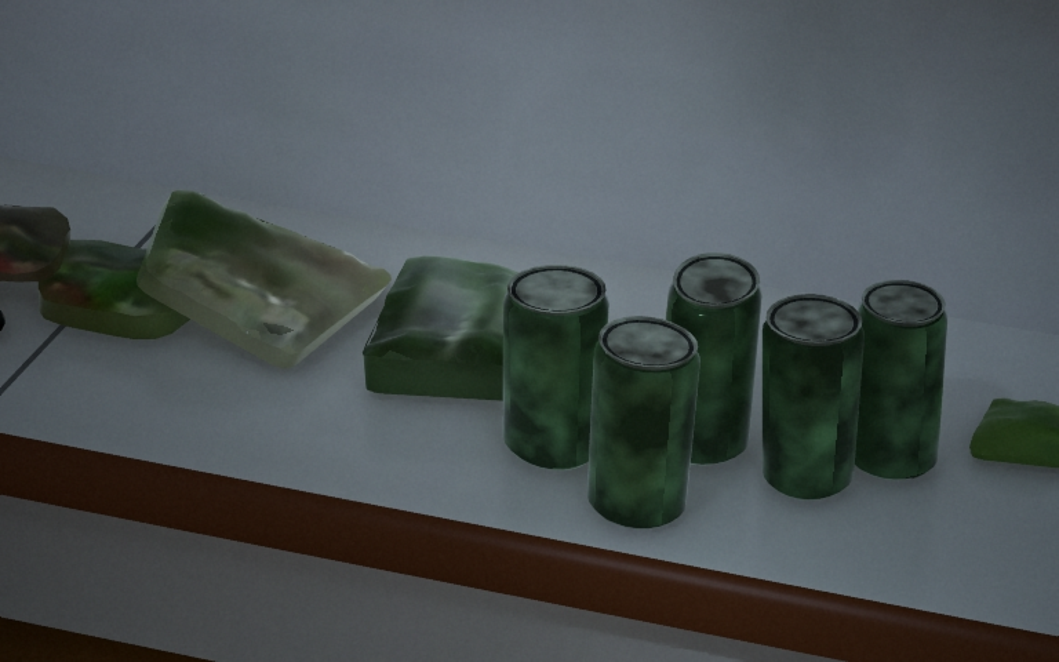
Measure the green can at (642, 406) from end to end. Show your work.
True size ≈ 12.4 cm
Opposite edges: (630, 527), (651, 317)
Apparent size = √((651 − 630)² + (527 − 317)²) = 211 px
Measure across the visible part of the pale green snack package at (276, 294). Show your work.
True size ≈ 13.8 cm
Opposite edges: (149, 244), (346, 322)
Apparent size = √((346 − 149)² + (322 − 244)²) = 212 px
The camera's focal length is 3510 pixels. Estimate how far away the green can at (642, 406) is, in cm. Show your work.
Distance from the camera = focal length × true size / apparent size = 3510 × 12.4 / 211 = 206.3 cm
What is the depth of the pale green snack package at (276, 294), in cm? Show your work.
Distance from the camera = focal length × true size / apparent size = 3510 × 13.8 / 212 = 228.5 cm
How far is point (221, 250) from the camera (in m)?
2.259
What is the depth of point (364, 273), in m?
2.285
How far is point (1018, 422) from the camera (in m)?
2.149
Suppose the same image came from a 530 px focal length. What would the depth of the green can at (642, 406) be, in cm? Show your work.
Distance from the camera = focal length × true size / apparent size = 530 × 12.4 / 211 = 31.1 cm
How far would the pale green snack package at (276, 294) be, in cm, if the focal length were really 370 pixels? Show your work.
Distance from the camera = focal length × true size / apparent size = 370 × 13.8 / 212 = 24.1 cm
